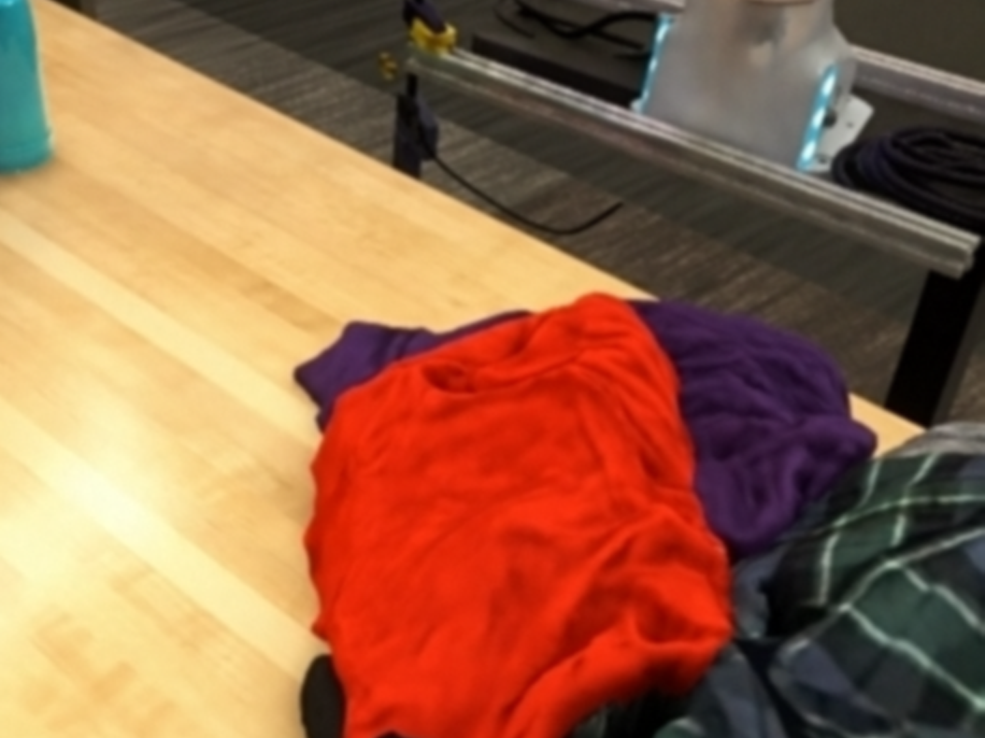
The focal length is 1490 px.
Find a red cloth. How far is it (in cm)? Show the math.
Location: (435, 582)
Opposite edges: (318, 614), (700, 507)
Apparent span = √((700 - 318)² + (614 - 507)²) = 397 px
Real span ≈ 17.9 cm
Depth = focal length × real span / apparent span = 1490 × 17.9 / 397 = 67.2 cm
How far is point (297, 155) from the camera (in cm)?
111.2
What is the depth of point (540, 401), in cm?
68.8
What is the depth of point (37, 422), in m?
0.839
